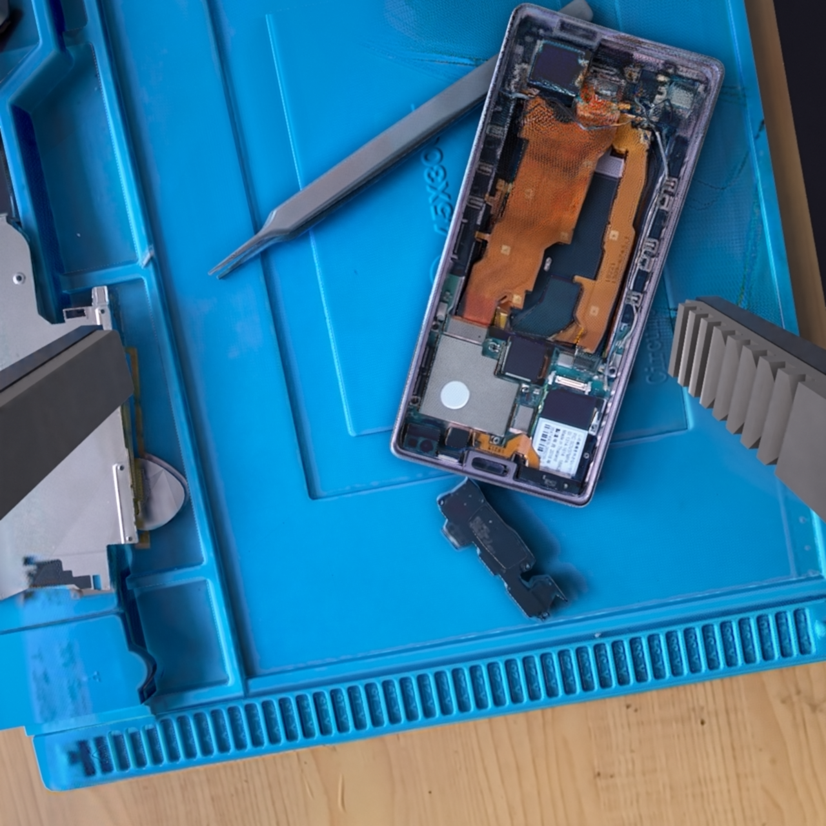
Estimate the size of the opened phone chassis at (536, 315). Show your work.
Actual span ≈ 15.3 cm
Edge pixels: (487, 482), (621, 32)
Apparent span = sqrt((621 - 487)^2 + (482 - 32)^2) = 470 px
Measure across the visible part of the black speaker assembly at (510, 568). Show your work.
Actual span ≈ 5.5 cm
Edge pixels: (447, 491), (549, 616)
Apparent span = sqrt((549 - 447)^2 + (616 - 491)^2) = 161 px
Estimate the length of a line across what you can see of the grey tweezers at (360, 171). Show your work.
Actual span ≈ 1.2 cm
Edge pixels: (349, 156), (370, 185)
Apparent span = sqrt((370 - 349)^2 + (185 - 156)^2) = 36 px
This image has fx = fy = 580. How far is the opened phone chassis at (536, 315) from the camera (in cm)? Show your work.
Depth = focal length * actual span / apparent span = 580 * 15.3 / 470 = 18.9 cm
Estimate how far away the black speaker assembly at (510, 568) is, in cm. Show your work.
Depth = focal length * actual span / apparent span = 580 * 5.5 / 161 = 19.8 cm
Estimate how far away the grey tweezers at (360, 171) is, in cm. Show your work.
Depth = focal length * actual span / apparent span = 580 * 1.2 / 36 = 19.3 cm
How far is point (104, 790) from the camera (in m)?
0.221
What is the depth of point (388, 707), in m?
0.214
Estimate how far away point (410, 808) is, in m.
0.219
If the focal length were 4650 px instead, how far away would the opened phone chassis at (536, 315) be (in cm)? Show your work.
Depth = focal length * actual span / apparent span = 4650 * 15.3 / 470 = 151.4 cm
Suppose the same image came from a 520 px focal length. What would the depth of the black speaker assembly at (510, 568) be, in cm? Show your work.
Depth = focal length * actual span / apparent span = 520 * 5.5 / 161 = 17.8 cm
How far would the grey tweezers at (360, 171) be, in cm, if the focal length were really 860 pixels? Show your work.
Depth = focal length * actual span / apparent span = 860 * 1.2 / 36 = 28.7 cm
